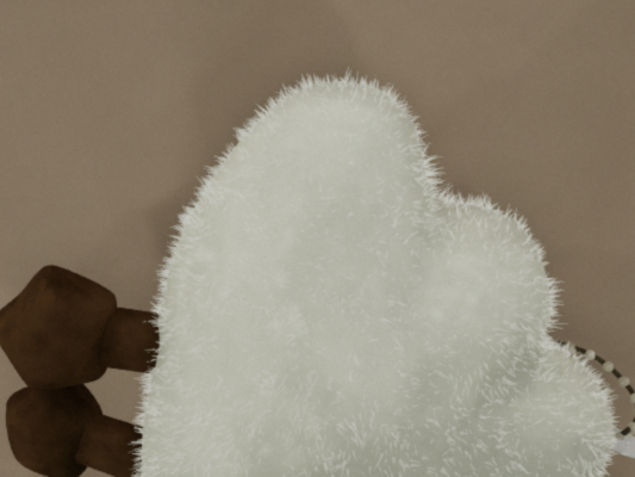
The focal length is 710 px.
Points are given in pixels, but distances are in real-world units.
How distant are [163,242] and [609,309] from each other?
0.372 feet

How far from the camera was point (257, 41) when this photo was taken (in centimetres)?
16.1

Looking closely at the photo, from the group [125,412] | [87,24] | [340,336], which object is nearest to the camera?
[340,336]

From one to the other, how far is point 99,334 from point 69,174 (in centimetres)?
7.0

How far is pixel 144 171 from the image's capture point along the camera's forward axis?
0.170 metres

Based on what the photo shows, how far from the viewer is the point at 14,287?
18.0 cm

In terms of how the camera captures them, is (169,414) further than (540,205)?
No

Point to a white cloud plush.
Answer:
[275,299]

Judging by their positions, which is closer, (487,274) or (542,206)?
(487,274)

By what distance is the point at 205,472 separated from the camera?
11.1 cm

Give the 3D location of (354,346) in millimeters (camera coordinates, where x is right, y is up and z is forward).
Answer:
(5, -15, 101)

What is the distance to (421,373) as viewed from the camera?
10.3 cm

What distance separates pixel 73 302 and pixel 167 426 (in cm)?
2.5

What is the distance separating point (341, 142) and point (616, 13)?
94 millimetres

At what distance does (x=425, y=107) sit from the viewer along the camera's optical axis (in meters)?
0.165

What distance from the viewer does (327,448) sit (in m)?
0.105

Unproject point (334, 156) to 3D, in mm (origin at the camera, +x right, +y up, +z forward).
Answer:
(2, 11, 99)

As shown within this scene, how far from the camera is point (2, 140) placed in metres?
0.168
